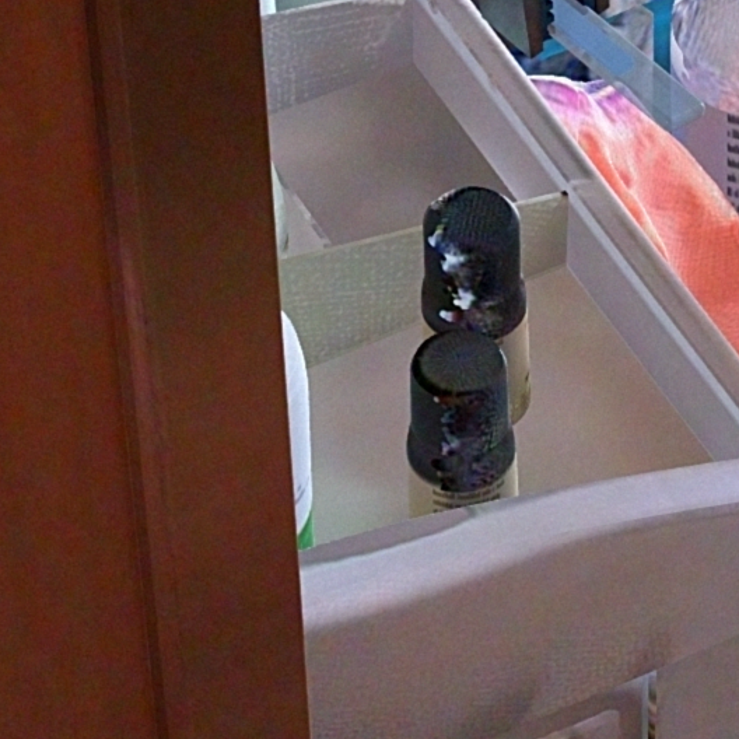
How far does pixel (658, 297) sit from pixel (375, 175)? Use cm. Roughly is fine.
9 cm

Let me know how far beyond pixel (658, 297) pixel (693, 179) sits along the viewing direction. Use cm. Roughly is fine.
19 cm

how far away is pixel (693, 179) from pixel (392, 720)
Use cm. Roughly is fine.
29 cm

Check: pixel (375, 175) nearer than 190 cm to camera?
yes

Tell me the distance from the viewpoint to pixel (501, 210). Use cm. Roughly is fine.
114 cm

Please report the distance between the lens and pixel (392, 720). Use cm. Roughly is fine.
111 cm

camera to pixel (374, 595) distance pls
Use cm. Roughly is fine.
108 cm

